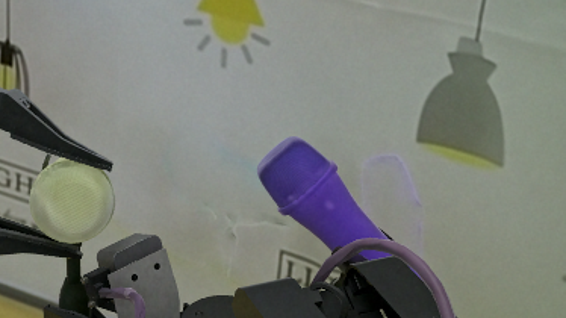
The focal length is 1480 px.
Checking: how far is the purple microphone at [310, 196] from my camera right now?
About 0.973m.
Checking: how far is the cream microphone at [68, 212] from my camera right now?
About 0.866m.
check: width of the cream microphone at [68, 212] < 0.1m?
Yes.
